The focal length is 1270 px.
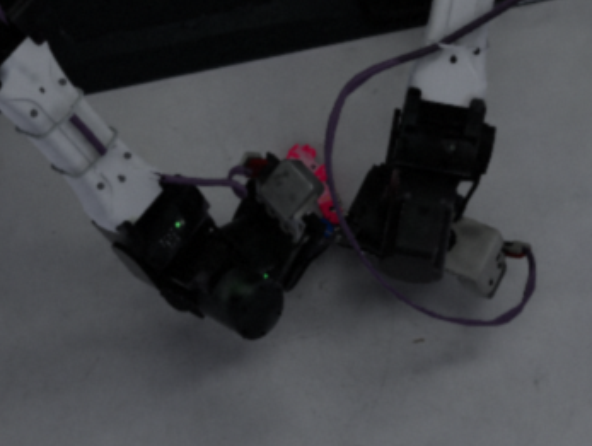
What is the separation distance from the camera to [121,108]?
1.374 meters

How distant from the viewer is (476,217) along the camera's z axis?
133.9cm

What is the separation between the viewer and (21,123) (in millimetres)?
1009

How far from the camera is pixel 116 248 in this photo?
1089mm

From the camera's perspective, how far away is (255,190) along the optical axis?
1195mm

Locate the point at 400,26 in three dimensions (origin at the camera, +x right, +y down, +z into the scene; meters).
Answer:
(0.115, -0.216, 1.414)

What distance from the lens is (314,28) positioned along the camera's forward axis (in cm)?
141.1

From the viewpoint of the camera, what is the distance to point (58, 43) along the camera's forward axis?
4.583 feet

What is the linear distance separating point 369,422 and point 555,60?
0.457 meters

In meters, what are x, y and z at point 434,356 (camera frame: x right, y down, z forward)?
(0.140, 0.135, 1.284)

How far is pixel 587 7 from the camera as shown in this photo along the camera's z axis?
1.433m

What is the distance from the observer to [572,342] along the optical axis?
4.241ft

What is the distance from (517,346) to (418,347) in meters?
0.101

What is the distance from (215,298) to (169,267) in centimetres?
5.1

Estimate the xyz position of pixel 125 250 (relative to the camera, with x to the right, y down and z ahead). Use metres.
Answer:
(-0.145, 0.023, 1.083)
